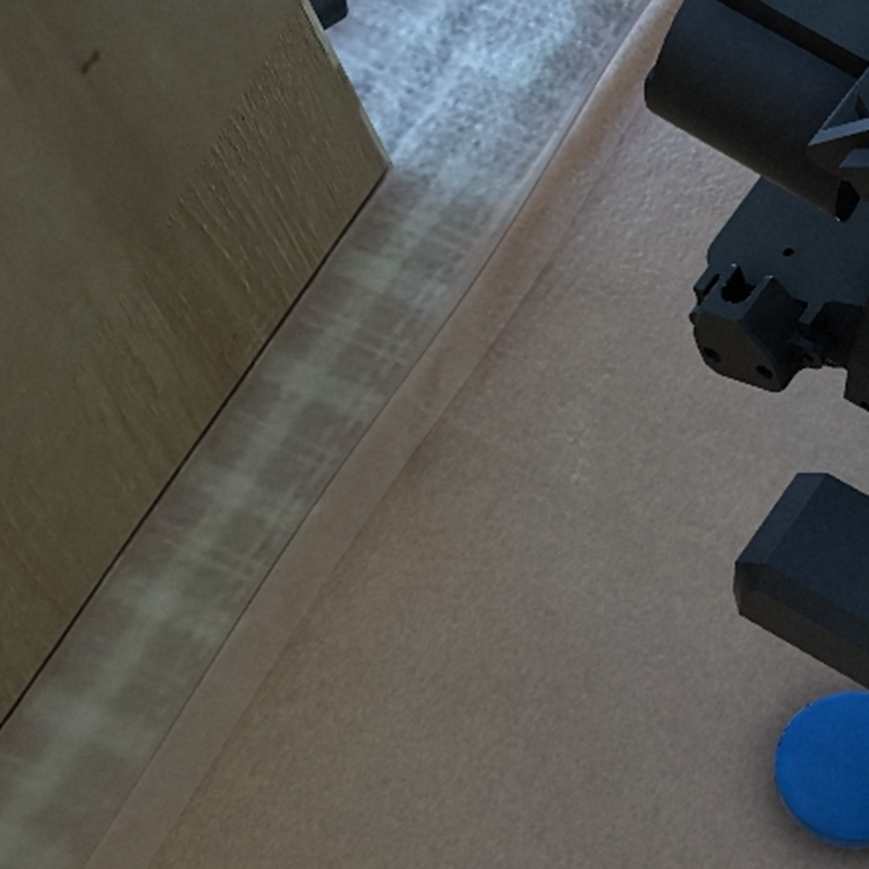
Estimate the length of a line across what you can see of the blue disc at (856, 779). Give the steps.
True size: about 5.4 cm
Endpoints: (856, 692), (856, 849)
Size in the image = 849 - 692 = 157 px
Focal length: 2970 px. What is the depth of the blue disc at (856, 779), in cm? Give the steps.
Distance = focal length * true size / size in the image = 2970 * 5.4 / 157 = 102.2 cm
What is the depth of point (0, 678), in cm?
100.4
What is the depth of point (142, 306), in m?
1.00
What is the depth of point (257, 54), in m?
1.01
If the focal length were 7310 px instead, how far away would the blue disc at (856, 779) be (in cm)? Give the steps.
Distance = focal length * true size / size in the image = 7310 * 5.4 / 157 = 251.4 cm
